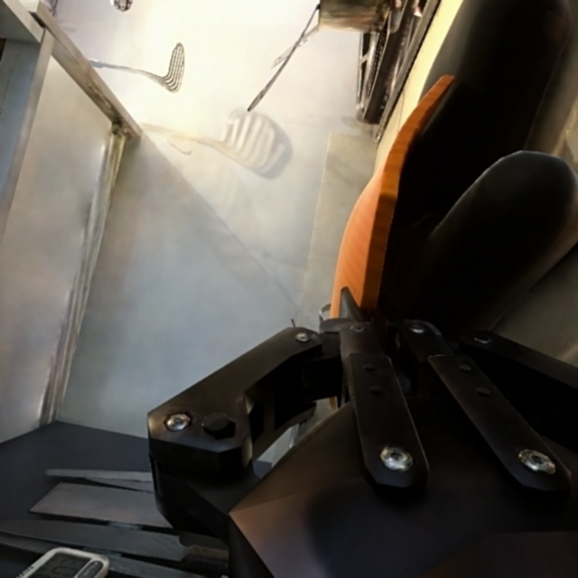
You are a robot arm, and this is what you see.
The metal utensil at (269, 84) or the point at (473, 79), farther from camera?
the metal utensil at (269, 84)
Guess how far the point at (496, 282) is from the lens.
roughly 14.6cm
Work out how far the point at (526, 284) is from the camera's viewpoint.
roughly 15.3cm
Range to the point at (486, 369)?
roughly 11.5cm
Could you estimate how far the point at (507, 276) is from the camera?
roughly 14.3cm
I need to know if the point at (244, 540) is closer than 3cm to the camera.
no
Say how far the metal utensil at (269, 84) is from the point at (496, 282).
roughly 49.5cm
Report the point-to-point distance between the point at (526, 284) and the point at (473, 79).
roughly 9.7cm
